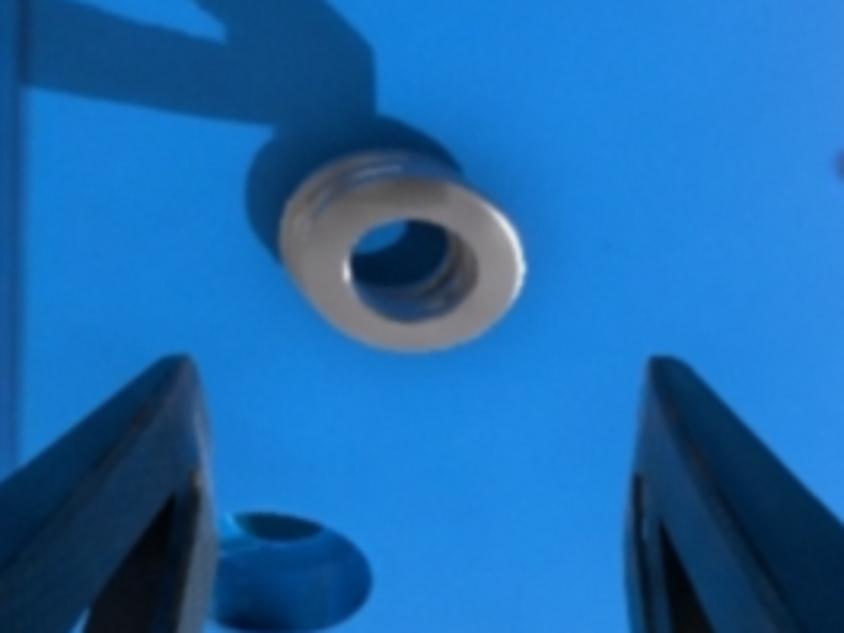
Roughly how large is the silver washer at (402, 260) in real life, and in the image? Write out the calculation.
Physical size ≈ 3.0 cm
Edges: (299, 260), (521, 260)
Apparent size = 521 - 299 = 222 px
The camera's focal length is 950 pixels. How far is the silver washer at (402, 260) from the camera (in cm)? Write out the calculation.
Distance = focal length × physical size / apparent size = 950 × 3.0 / 222 = 12.8 cm
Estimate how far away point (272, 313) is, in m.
0.144
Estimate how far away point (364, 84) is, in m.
0.121
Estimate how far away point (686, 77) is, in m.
0.121
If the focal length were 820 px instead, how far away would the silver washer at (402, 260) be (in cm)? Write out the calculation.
Distance = focal length × physical size / apparent size = 820 × 3.0 / 222 = 11.1 cm
